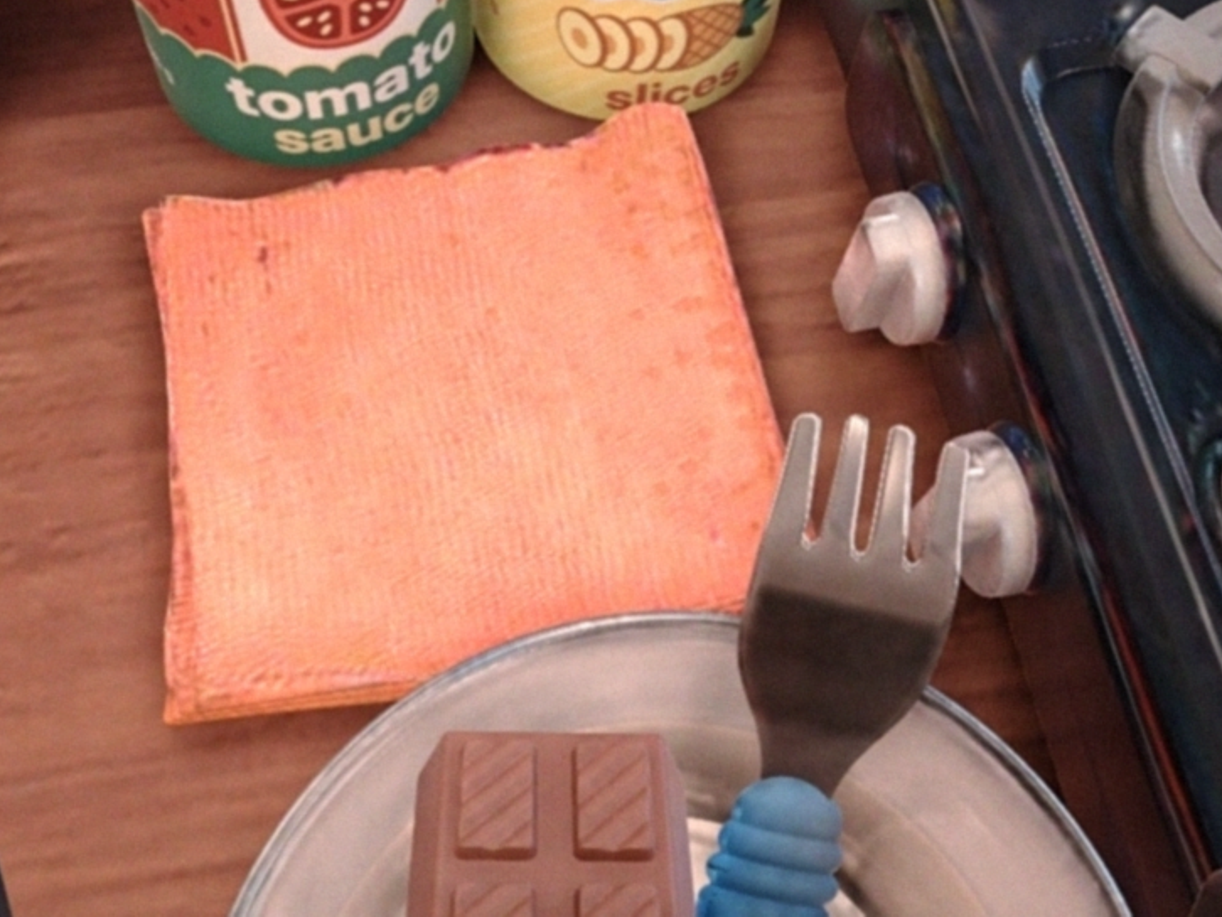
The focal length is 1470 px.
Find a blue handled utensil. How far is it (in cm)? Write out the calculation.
Location: (858, 653)
Endpoints: (736, 655), (916, 700)
Span in the image = √((916 - 736)² + (700 - 655)²) = 186 px
True span ≈ 2.4 cm
Depth = focal length · true span / span in the image = 1470 · 2.4 / 186 = 19.0 cm
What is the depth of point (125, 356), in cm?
26.9
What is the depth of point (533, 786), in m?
0.176
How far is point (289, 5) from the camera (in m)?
0.249
